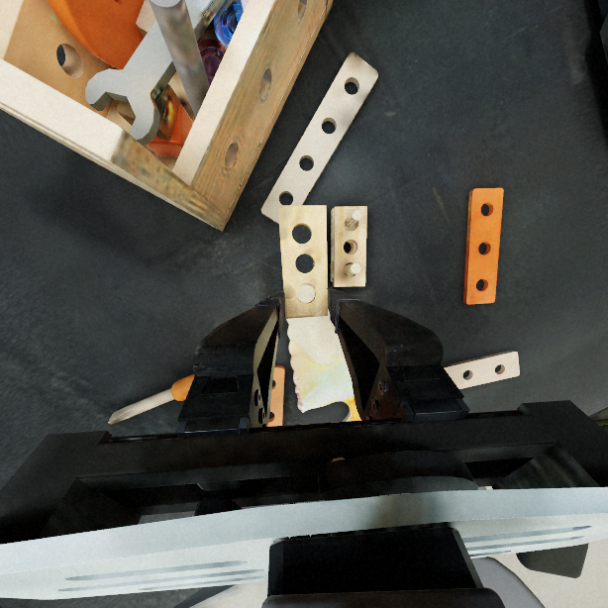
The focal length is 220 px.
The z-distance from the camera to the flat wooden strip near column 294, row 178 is 19 cm.
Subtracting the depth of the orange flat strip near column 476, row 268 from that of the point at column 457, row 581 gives -19 cm.
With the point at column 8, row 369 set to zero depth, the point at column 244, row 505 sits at -14 cm.
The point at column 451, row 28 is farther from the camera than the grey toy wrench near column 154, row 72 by 5 cm.
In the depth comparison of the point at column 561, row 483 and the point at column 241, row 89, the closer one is the point at column 561, row 483.
